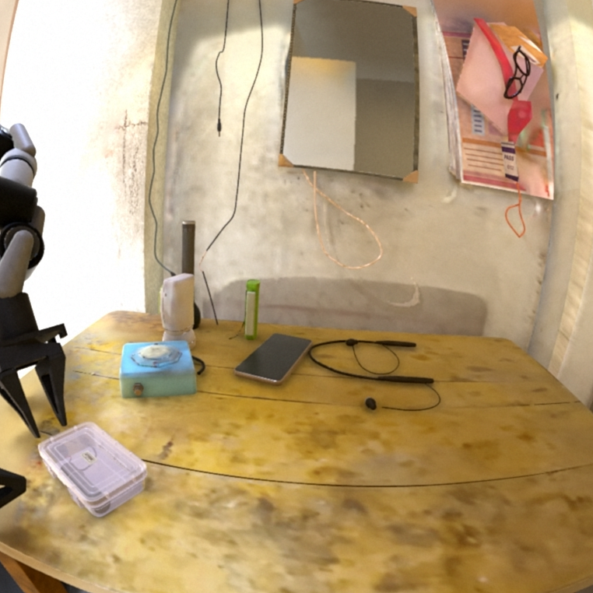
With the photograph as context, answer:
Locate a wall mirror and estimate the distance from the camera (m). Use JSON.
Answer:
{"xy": [360, 60], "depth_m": 0.708}

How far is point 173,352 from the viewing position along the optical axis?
483mm

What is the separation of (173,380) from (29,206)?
11.01 inches

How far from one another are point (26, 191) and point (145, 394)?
295mm

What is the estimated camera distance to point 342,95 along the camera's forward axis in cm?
73.3

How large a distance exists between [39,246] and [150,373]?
211 mm

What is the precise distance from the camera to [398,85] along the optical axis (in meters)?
0.717

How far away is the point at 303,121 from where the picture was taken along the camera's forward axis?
2.479ft

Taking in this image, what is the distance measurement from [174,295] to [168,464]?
28.7 cm

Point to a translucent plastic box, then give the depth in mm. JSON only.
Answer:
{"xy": [103, 486], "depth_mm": 247}

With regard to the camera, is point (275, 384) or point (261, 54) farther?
point (261, 54)

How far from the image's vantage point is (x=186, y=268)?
0.647 meters

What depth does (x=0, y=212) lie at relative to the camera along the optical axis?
11.56 inches

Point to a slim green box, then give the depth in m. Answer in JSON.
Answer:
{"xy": [252, 328], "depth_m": 0.643}

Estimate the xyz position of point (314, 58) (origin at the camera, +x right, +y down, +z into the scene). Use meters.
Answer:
(0.051, -0.545, 0.716)

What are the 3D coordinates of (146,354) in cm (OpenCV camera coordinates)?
(-20.2, 8.0, 46.2)

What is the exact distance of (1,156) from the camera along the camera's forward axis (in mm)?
439

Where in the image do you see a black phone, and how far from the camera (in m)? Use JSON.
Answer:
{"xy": [276, 353], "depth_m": 0.583}

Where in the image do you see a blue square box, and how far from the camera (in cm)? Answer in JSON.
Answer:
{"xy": [175, 367], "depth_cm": 45.3}

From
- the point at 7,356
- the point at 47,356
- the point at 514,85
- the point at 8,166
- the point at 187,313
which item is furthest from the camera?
the point at 514,85

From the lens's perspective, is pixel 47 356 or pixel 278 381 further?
pixel 278 381

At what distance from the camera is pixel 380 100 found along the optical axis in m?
0.729

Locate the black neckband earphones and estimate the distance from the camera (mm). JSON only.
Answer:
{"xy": [411, 379], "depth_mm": 526}
